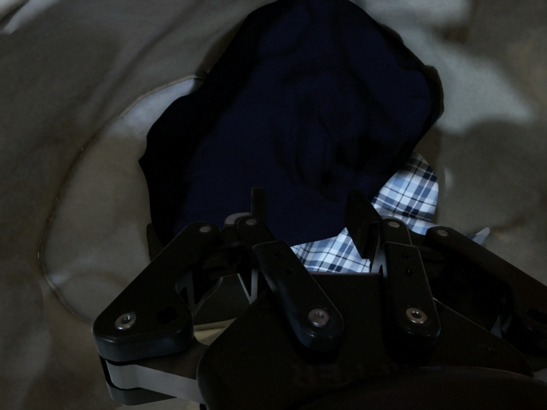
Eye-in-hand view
the surface at (x=502, y=74) camera range: 19.1 centimeters
the surface at (x=78, y=342) camera range: 37.5 centimeters
the surface at (x=71, y=71) camera range: 17.0 centimeters
required lateral move for the surface at (x=78, y=342): left
EE-frame vertical error the surface at (x=502, y=74): 6.5 centimeters up
the surface at (x=502, y=74) L/R of the jaws: right
Wrist camera up/down from the gripper's centerline toward the surface at (x=71, y=71): up
lateral correction for the surface at (x=71, y=71): left
